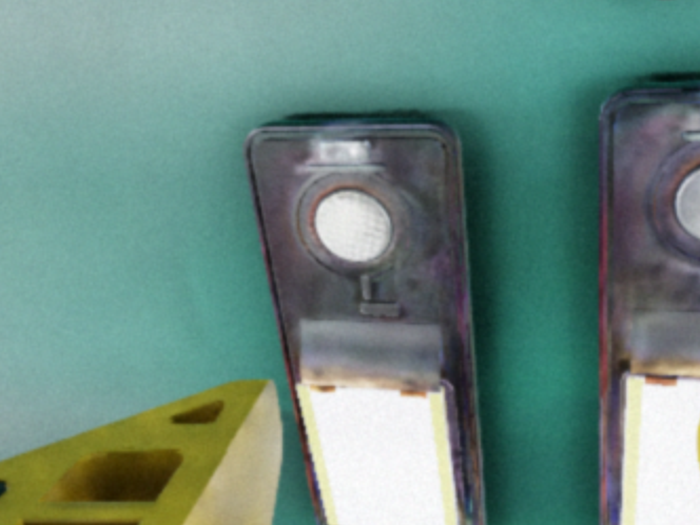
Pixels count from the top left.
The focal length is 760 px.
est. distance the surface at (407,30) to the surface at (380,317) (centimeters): 6.3
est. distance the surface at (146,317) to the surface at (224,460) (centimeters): 13.0
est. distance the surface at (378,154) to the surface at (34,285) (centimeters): 11.1
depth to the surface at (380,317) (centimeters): 17.2
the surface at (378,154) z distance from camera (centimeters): 15.3
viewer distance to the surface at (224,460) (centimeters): 8.2
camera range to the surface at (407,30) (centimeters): 14.9
